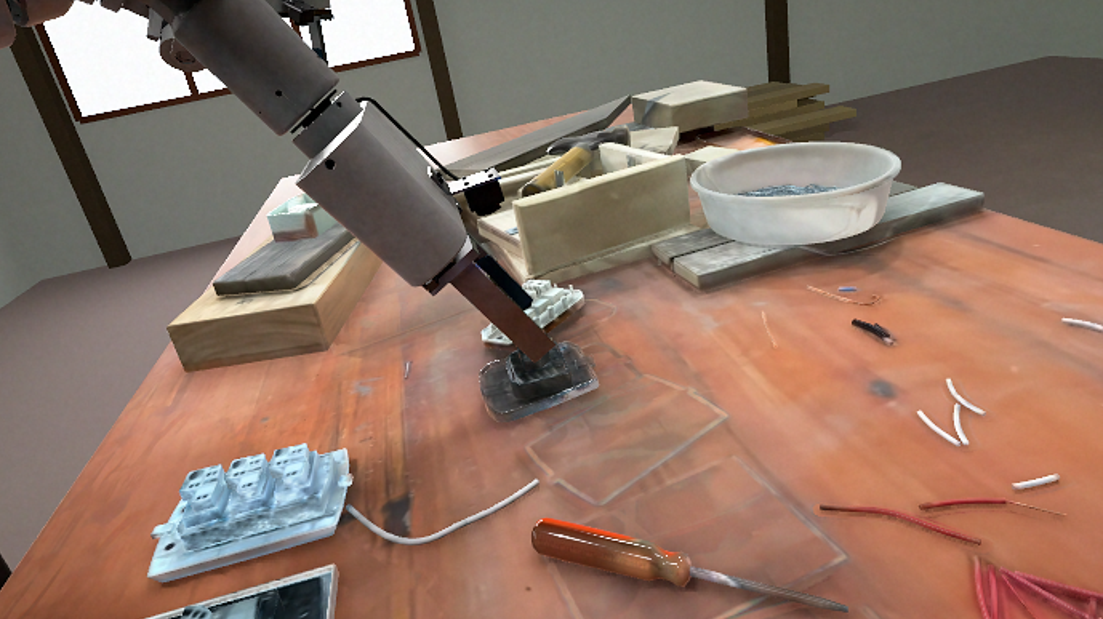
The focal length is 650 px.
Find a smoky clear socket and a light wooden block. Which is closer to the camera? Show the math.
Smoky clear socket: pixel (529, 384), depth ~ 45.7 cm
Light wooden block: pixel (202, 341), depth ~ 60.0 cm
Comparison: 45.7 < 60.0
Answer: smoky clear socket
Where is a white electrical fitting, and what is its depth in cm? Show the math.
Pixel: (247, 509)
Edges: (150, 534), (351, 479)
Size in the image = sqrt((351 - 150)**2 + (534 - 479)**2) = 208 px
Actual size ~ 12.2 cm
Depth = focal length * actual size / size in the image = 650 * 12.2 / 208 = 38.1 cm
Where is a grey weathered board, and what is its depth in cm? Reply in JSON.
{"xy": [276, 275], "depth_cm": 62.1}
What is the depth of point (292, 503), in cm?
38.0
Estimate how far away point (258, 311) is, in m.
0.592
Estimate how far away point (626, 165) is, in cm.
76.7
